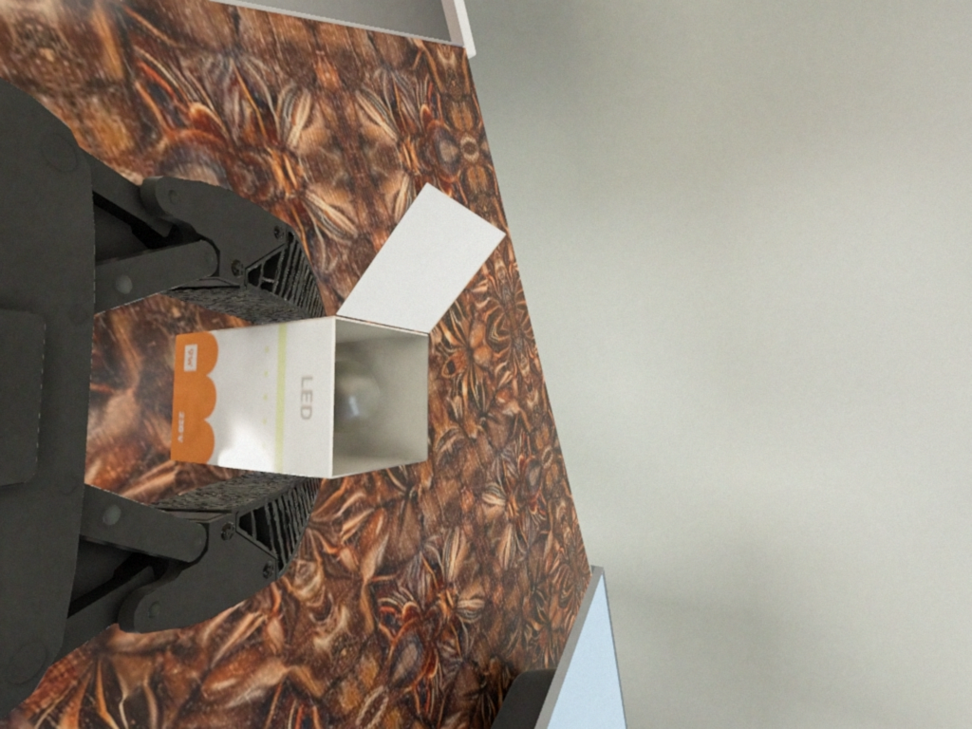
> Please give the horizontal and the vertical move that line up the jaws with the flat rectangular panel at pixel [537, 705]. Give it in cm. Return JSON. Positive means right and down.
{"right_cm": 8.5, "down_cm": 26.6}
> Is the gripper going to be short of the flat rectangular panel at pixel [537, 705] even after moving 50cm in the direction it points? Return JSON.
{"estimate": false}
